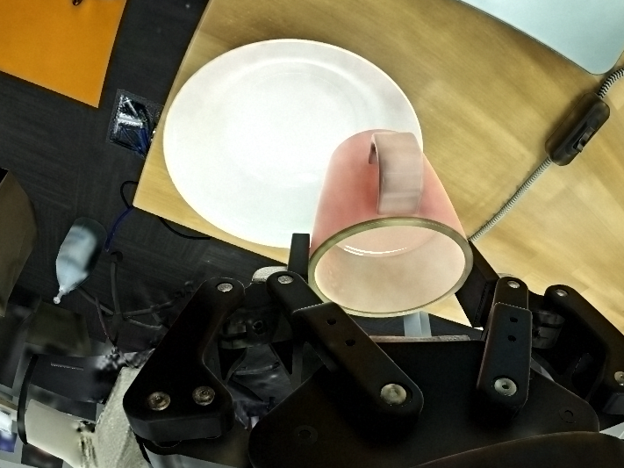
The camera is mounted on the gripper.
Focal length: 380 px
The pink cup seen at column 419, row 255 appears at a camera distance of 178 mm.
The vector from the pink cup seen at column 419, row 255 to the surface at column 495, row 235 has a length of 215 mm.
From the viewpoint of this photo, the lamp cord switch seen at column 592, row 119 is 222 mm away.
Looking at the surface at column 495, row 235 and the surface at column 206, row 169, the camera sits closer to the surface at column 206, row 169.
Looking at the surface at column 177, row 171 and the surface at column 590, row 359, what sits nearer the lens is the surface at column 590, row 359.
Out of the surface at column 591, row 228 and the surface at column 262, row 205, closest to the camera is the surface at column 262, row 205.
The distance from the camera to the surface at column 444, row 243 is 165 mm.
